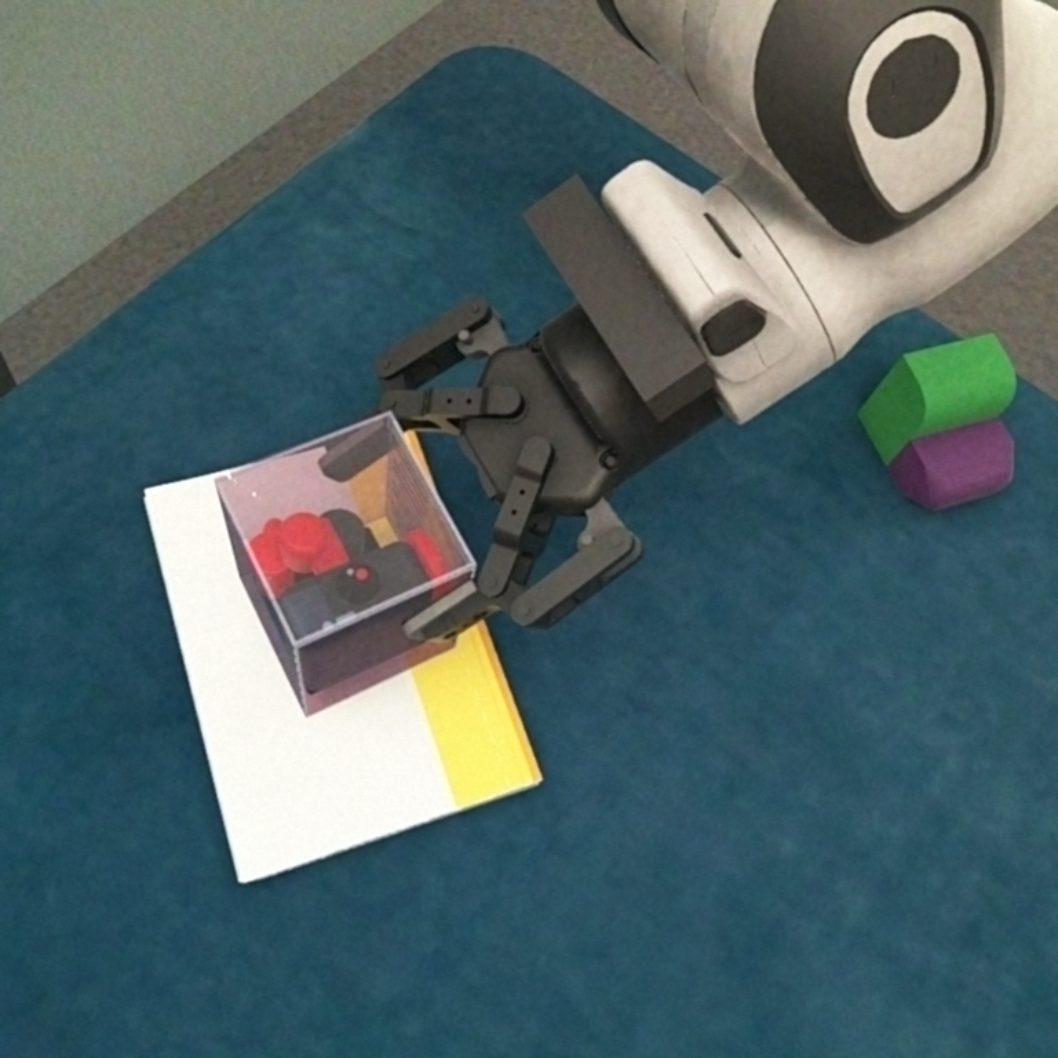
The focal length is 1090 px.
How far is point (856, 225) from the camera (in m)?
0.383
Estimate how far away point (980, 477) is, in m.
0.633
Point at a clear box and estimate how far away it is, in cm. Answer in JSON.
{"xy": [372, 555], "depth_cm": 44.2}
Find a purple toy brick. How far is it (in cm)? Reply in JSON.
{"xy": [942, 477], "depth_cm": 62.8}
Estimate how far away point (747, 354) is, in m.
0.410
